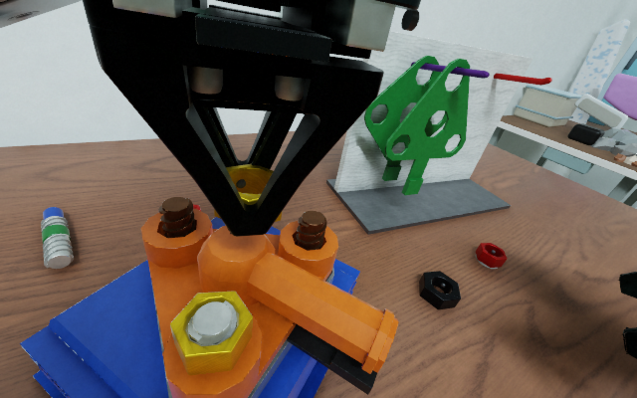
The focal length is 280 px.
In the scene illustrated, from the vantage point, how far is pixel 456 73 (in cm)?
30.5

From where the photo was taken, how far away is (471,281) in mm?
333

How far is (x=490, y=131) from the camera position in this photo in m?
0.51

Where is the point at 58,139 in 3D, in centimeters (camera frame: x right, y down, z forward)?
(-41.3, -9.4, 43.9)

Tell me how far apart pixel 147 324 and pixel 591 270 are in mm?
539

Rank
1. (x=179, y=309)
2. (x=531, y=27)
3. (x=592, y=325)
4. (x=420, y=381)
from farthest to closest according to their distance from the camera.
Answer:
(x=531, y=27) > (x=592, y=325) > (x=420, y=381) > (x=179, y=309)

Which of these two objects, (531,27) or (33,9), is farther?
(531,27)

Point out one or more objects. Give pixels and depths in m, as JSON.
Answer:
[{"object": "gasket", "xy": [457, 114], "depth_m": 0.343}, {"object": "hexagonal nut", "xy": [239, 339], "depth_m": 0.116}, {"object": "stud", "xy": [57, 241], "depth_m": 0.262}, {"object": "brown threaded bolt", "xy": [310, 221], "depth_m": 0.185}]

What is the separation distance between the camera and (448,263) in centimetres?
35.4

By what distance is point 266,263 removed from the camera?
0.16 m

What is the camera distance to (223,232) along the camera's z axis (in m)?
0.17

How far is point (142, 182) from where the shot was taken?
0.39 m

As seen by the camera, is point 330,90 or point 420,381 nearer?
point 330,90

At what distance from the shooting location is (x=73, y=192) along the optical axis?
350 millimetres

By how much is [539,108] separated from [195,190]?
49.79 inches

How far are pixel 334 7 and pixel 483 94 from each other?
48.1 cm

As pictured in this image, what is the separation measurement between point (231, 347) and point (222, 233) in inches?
2.77

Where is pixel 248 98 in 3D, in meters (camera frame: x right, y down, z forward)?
(-0.019, -0.028, 0.077)
